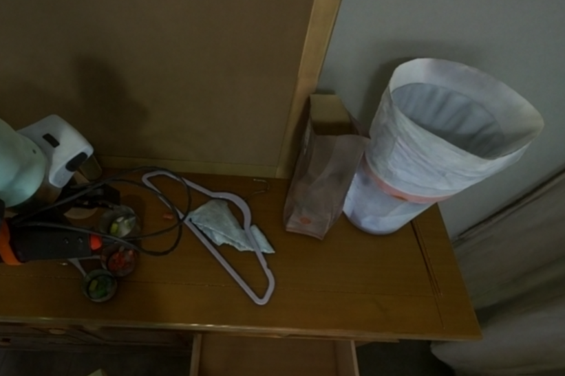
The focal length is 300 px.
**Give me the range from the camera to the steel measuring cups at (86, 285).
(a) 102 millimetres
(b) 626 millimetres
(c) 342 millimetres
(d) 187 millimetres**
(b)

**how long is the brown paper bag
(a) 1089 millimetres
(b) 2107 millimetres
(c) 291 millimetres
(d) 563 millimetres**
(c)

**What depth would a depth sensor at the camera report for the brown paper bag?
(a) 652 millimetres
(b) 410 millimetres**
(a)

